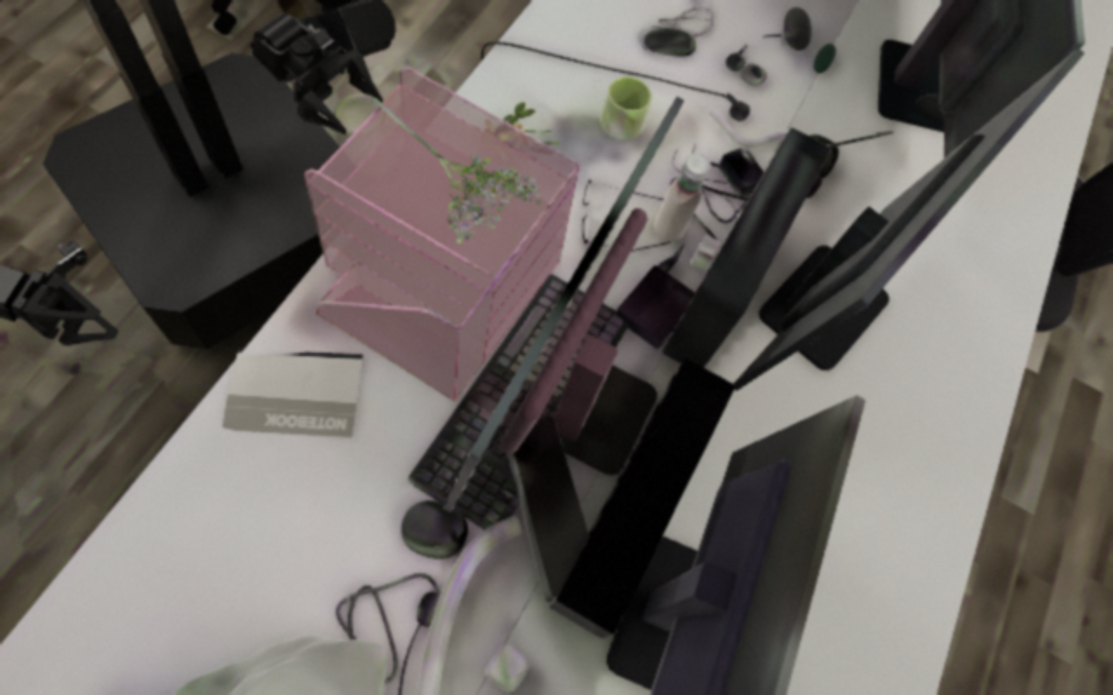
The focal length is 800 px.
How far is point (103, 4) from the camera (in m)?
1.43
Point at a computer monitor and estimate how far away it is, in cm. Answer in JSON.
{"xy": [590, 424], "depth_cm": 127.1}
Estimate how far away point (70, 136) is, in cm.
197.6
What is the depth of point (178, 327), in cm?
190.4
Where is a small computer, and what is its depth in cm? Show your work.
Position in the image: (750, 249)
Edges: (725, 238), (770, 264)
Apparent size = sqrt((770 - 725)**2 + (264 - 238)**2) = 52 px
Real size ~ 7.5 cm
Depth = focal length * real size / apparent size = 800 * 7.5 / 52 = 115.4 cm
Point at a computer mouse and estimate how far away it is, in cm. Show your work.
Position in the image: (444, 527)
Edges: (405, 516), (463, 545)
Apparent size = sqrt((463 - 405)**2 + (545 - 516)**2) = 65 px
Real size ~ 9.7 cm
Depth = focal length * real size / apparent size = 800 * 9.7 / 65 = 119.4 cm
